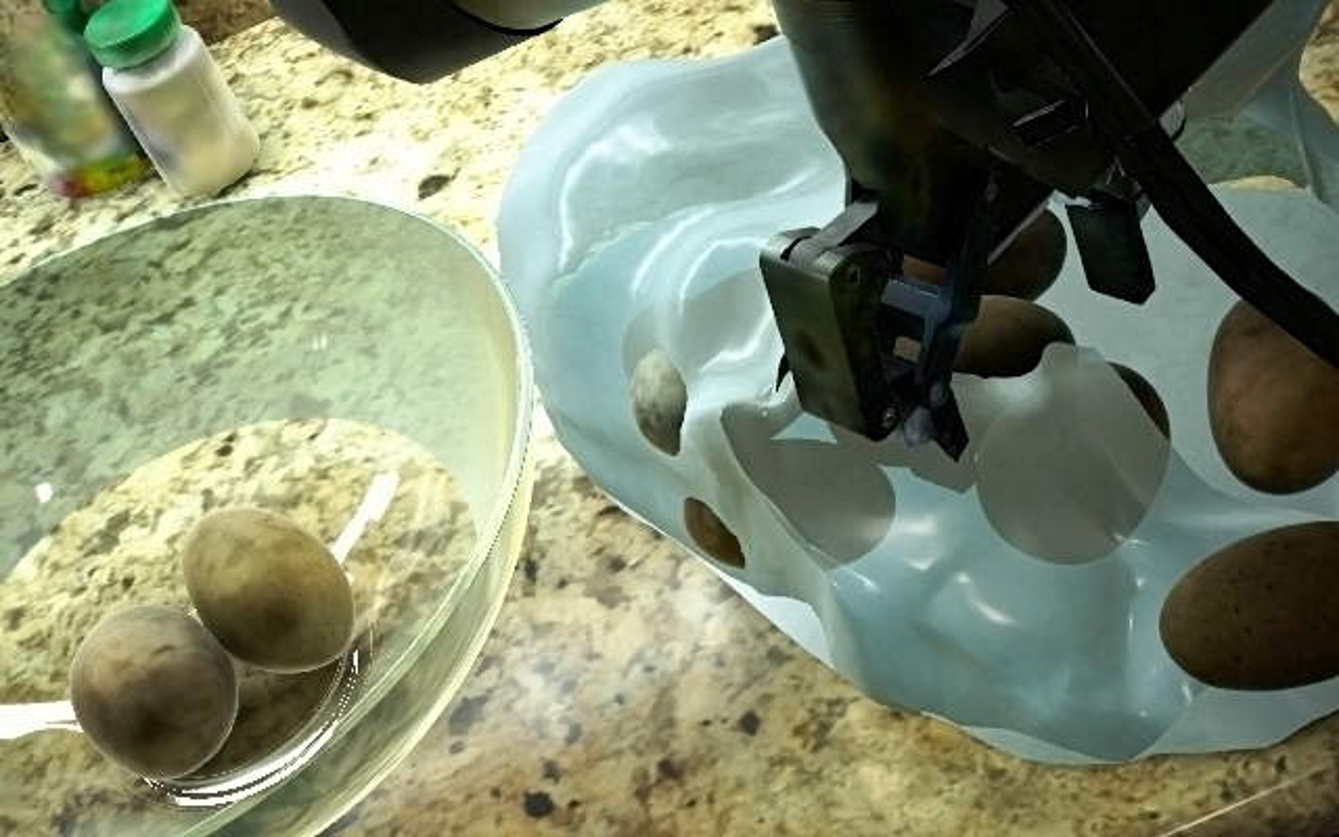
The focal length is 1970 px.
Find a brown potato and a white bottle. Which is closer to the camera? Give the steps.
Brown potato: pixel (174, 712), depth ≈ 62.2 cm
White bottle: pixel (203, 147), depth ≈ 89.1 cm
Comparison: 62.2 < 89.1
Closer to the camera: brown potato
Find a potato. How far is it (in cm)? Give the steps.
Pixel: (1268, 630)
Opposite edges: (1249, 535), (1249, 690)
Size in the image = 690 - 535 = 155 px
Actual size ≈ 4.3 cm
Distance from the camera = focal length · actual size / size in the image = 1970 · 4.3 / 155 = 54.7 cm
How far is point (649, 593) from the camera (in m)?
0.660
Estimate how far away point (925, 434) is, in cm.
55.8
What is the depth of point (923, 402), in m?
0.544
